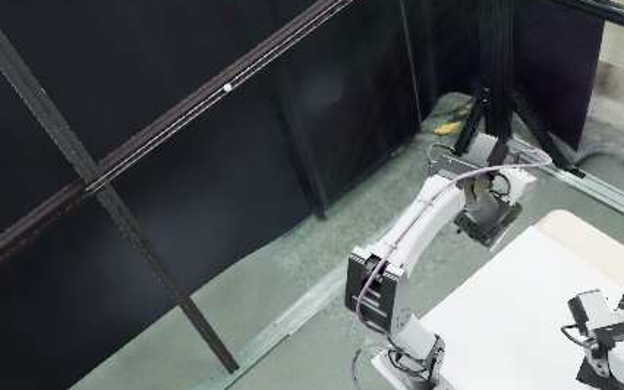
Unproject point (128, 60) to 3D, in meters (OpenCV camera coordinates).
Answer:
(-0.505, -0.368, 1.725)

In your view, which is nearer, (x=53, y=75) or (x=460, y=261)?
(x=53, y=75)

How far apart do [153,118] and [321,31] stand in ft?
2.012

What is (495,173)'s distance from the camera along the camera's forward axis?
3.555 ft

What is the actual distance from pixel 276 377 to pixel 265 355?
92mm

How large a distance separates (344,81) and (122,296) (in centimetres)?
108.4

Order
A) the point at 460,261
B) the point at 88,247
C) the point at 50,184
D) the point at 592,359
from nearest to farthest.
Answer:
the point at 592,359 → the point at 50,184 → the point at 88,247 → the point at 460,261

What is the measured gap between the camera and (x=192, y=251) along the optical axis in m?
2.256

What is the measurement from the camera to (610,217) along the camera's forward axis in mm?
2176

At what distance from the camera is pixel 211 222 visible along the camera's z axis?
2237 millimetres

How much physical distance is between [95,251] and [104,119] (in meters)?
0.464

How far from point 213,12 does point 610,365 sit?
137.1 cm

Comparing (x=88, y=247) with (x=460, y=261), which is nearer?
(x=88, y=247)

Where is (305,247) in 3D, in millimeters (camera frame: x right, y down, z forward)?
(-26, 202, 2419)

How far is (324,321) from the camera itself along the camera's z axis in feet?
7.141

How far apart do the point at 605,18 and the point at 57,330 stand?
195.4cm

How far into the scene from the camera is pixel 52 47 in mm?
1591

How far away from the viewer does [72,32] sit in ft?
5.286

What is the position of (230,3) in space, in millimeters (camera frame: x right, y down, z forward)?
(-234, -551, 1810)

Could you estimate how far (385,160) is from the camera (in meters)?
2.623

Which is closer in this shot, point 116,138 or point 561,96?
point 116,138

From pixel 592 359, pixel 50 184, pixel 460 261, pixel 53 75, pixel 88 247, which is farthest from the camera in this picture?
pixel 460 261

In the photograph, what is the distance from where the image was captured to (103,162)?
56.67 inches
